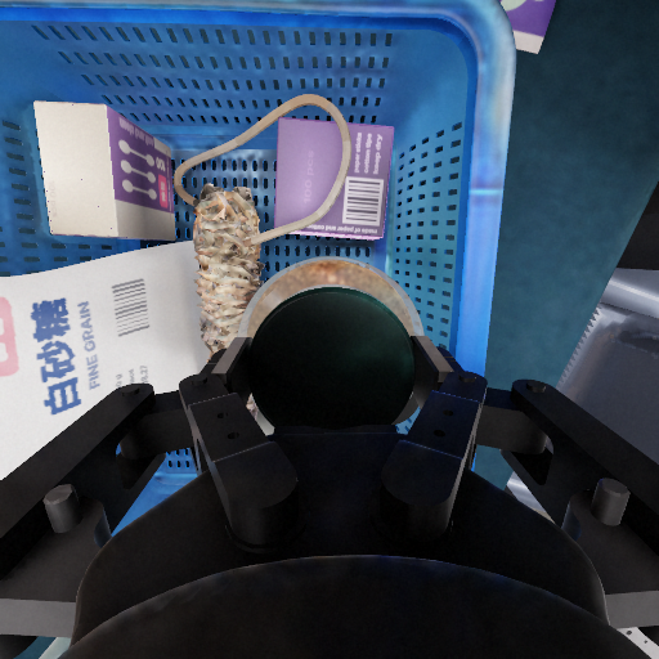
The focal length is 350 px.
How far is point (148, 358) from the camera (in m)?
0.221
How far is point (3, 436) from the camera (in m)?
0.181
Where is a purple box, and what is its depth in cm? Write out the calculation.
Location: (313, 162)
Edge pixels: (275, 172), (337, 175)
Size in the image = √((337 - 275)² + (175 - 172)²) = 62 px
True size ≈ 3.7 cm
Depth = focal length × true size / size in the image = 350 × 3.7 / 62 = 20.9 cm
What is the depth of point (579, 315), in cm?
28.7
